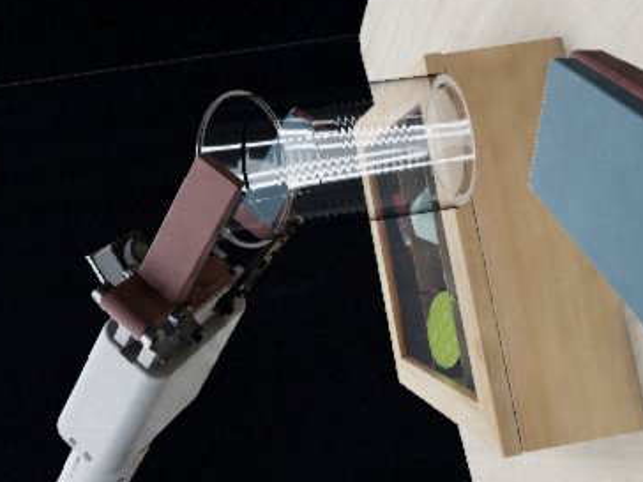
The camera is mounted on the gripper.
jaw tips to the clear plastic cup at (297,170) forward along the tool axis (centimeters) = 12.8
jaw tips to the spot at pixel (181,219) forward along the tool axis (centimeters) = 13.6
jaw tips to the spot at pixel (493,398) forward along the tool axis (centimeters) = 19.3
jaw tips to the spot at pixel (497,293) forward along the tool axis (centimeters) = 22.3
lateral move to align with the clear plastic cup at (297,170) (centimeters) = 1.4 to the right
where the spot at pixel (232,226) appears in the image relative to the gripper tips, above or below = below
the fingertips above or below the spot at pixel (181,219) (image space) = above
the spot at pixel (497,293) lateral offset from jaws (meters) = 0.133 to the right
